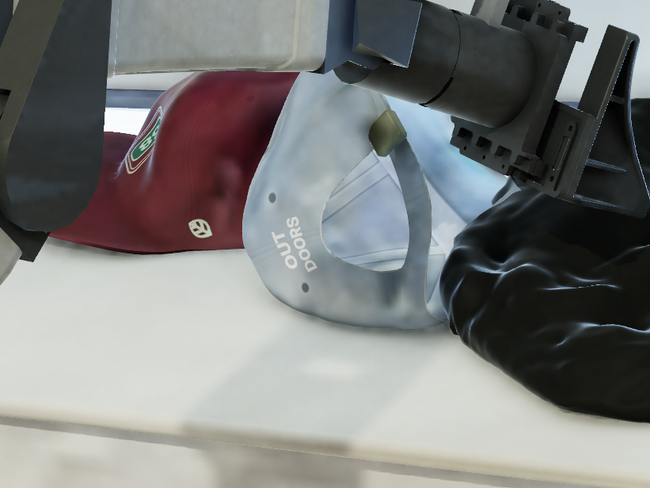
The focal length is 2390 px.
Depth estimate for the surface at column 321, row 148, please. ~1.49 m
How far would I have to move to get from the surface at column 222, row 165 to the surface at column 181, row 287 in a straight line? ~0.09 m
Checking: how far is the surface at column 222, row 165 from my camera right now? ~1.60 m
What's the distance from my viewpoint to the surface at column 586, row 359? ~1.34 m
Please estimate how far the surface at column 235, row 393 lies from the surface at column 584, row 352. ~0.21 m
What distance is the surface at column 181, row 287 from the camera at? ~1.57 m
